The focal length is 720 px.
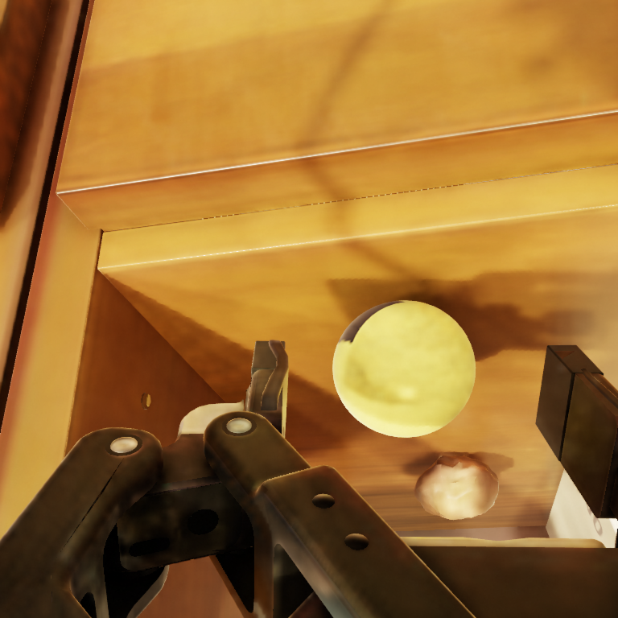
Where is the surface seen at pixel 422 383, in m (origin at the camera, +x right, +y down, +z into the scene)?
(0.027, 0.018, 0.174)

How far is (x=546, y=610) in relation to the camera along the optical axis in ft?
0.287

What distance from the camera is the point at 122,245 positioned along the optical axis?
0.191 metres

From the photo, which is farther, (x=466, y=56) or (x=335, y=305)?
(x=335, y=305)

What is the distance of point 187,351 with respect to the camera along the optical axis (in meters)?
0.236

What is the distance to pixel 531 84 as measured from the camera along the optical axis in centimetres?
16.3

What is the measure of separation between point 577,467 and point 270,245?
3.41 inches

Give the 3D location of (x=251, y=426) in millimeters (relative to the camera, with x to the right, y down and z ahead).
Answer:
(-10, 20, 122)

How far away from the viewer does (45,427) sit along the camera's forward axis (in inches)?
6.71

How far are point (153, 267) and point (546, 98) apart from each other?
0.341 ft

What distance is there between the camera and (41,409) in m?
0.173

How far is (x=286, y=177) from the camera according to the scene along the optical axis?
17.5 centimetres

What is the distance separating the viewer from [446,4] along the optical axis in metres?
0.180

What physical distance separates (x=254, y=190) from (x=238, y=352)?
0.073m

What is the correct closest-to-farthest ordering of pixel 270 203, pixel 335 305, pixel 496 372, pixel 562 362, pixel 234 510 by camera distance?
1. pixel 234 510
2. pixel 562 362
3. pixel 270 203
4. pixel 335 305
5. pixel 496 372

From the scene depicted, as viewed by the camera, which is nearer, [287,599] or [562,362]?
[287,599]

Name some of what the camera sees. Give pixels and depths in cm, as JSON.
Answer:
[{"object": "ball", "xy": [403, 352], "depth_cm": 17.5}, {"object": "seashell", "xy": [454, 477], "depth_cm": 32.2}]

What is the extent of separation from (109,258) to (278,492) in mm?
111
